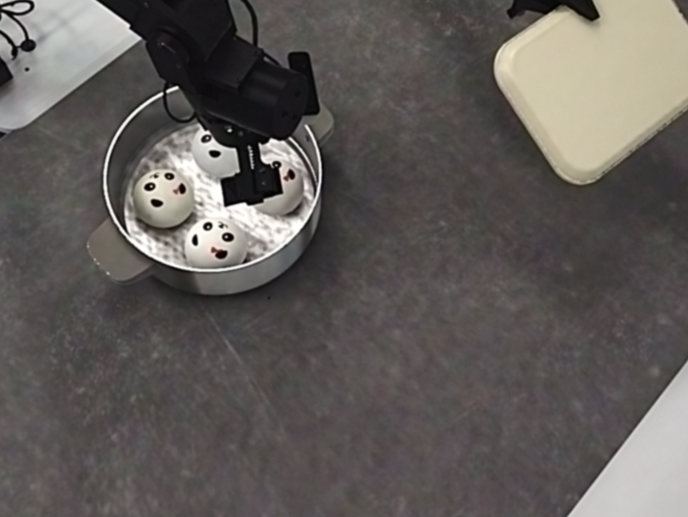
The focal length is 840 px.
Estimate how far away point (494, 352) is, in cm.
95.0
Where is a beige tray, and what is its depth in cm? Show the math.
Position in the image: (560, 94)
Edges: (560, 6), (650, 137)
Span in pixels = sqrt((650 - 560)^2 + (137 - 6)^2) = 159 px
Actual span: about 17.0 cm
Depth = focal length * actual span / span in pixels = 840 * 17.0 / 159 = 89.8 cm
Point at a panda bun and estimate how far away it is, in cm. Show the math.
Position in the image: (156, 190)
Edges: (132, 198), (194, 198)
Span in pixels = 194 - 132 = 62 px
Actual span: about 6.9 cm
Depth = focal length * actual span / span in pixels = 840 * 6.9 / 62 = 93.5 cm
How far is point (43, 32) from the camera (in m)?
1.07
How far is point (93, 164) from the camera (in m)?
1.01
